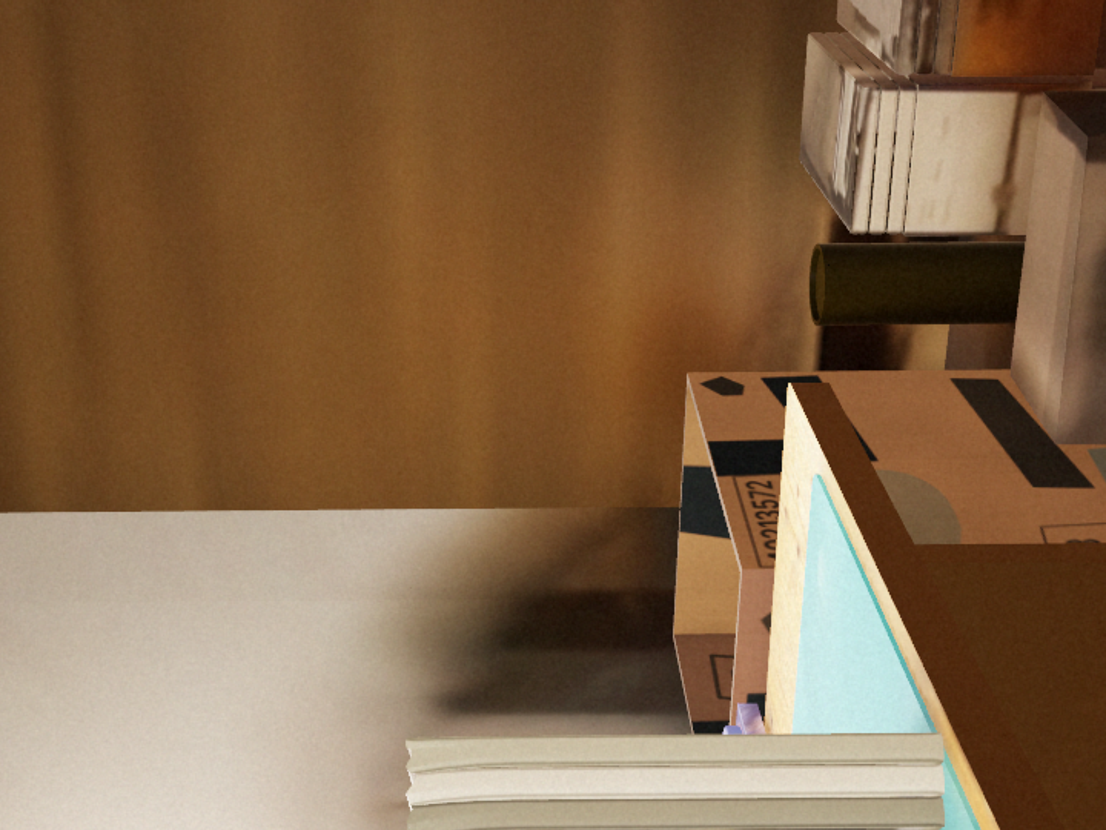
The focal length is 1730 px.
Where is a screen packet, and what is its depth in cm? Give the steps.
Location: (699, 744)
Endpoints: (408, 760), (942, 740)
Span in the image = √((942 - 408)² + (760 - 740)²) = 534 px
Physical span ≈ 16.3 cm
Distance = focal length · physical span / span in the image = 1730 · 16.3 / 534 = 52.8 cm
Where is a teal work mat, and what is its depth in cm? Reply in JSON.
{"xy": [859, 672], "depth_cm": 64.3}
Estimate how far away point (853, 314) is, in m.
1.17
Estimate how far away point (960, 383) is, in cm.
110.8
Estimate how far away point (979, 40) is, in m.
1.01
